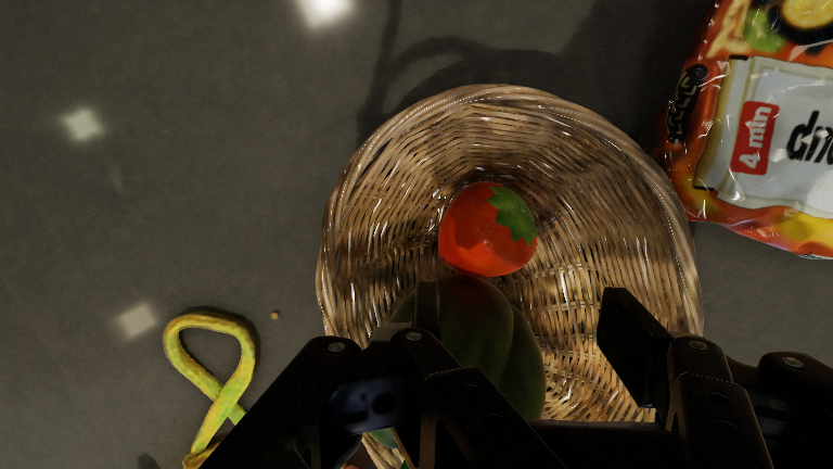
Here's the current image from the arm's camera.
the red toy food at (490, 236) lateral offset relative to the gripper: left 0.004 meters
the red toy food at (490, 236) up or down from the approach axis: up
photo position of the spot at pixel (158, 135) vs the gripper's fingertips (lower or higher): higher
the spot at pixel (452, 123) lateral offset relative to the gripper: left 0.021 meters
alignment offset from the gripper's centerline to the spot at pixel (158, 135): left 0.182 meters and up 0.048 meters
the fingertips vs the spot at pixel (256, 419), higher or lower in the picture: higher
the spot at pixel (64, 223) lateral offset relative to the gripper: left 0.255 meters
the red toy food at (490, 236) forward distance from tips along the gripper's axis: 0.044 meters
